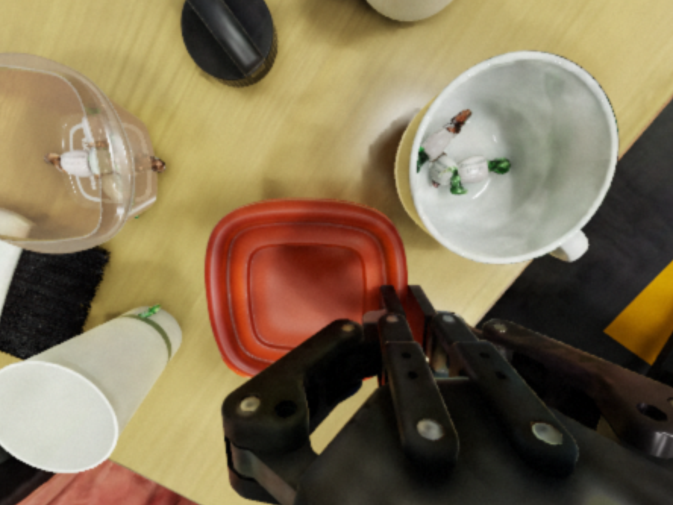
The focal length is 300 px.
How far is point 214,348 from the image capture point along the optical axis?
0.31 m

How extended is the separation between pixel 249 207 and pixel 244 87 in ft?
0.49

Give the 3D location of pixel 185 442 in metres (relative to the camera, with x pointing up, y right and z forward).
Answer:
(-0.211, -0.168, 0.338)

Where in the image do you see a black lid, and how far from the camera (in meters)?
(238,46), 0.183 meters

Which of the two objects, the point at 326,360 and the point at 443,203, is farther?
the point at 443,203

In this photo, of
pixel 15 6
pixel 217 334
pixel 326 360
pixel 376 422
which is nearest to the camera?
pixel 376 422

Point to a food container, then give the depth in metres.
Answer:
[3, 182], 0.221 metres

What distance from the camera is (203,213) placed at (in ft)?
0.89

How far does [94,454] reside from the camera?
217 millimetres

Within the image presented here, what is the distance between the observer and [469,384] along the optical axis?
90 millimetres

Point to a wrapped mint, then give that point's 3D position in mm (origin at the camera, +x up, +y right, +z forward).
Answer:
(75, 158), at (77, -215, 243)

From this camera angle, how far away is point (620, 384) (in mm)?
86

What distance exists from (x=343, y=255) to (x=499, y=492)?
0.382ft

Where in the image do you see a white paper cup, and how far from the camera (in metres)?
(50,392), 0.236 metres

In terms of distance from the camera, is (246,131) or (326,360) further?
(246,131)

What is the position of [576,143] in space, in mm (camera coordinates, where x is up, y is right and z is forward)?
(71, 155, 191)

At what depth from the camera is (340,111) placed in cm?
24.8

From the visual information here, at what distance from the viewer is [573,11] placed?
22.8 centimetres

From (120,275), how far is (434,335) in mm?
298

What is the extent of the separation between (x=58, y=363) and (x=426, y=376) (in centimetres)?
23.0

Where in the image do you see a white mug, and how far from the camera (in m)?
[544, 208], 0.213 m

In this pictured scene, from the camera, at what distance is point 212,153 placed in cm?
25.8
